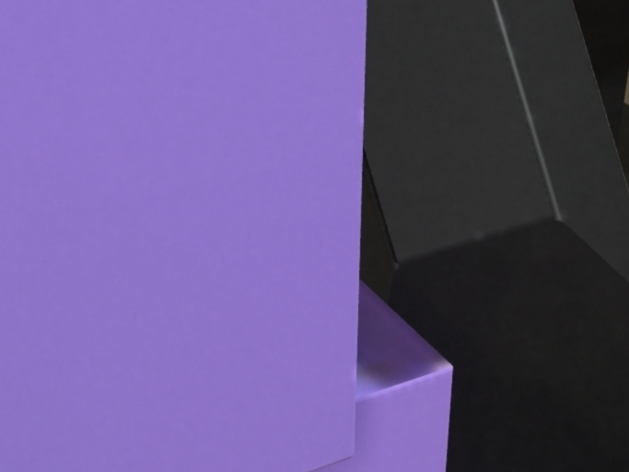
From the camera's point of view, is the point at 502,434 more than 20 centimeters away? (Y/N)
Y.

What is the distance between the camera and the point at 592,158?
41.1 centimeters.

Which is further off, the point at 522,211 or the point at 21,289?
The point at 522,211.

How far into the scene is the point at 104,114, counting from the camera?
14.5 centimeters.

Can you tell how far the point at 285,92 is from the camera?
15.5 centimeters.

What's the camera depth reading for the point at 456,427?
43.5 centimeters.

